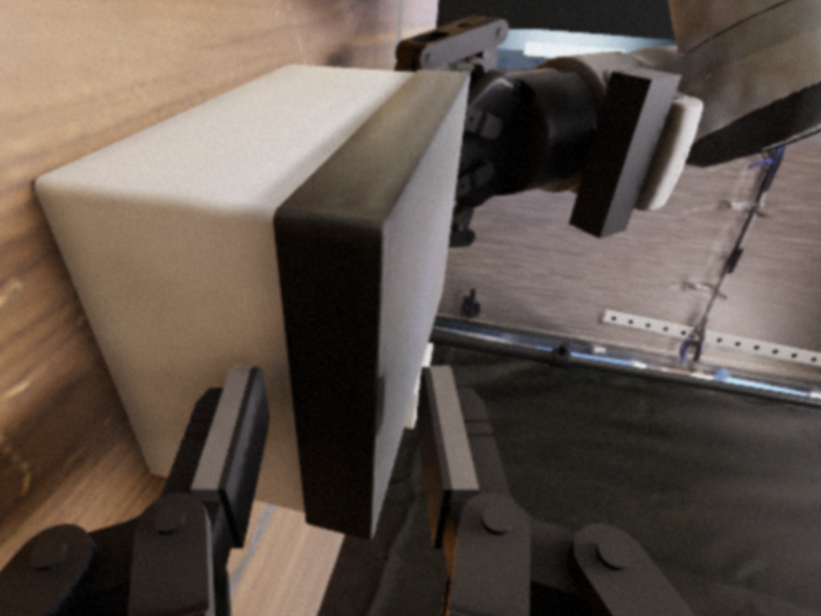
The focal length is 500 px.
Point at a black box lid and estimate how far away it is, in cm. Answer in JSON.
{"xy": [369, 201], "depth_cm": 10.4}
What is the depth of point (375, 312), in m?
0.11
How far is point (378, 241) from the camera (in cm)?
9.7
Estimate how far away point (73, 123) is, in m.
0.12
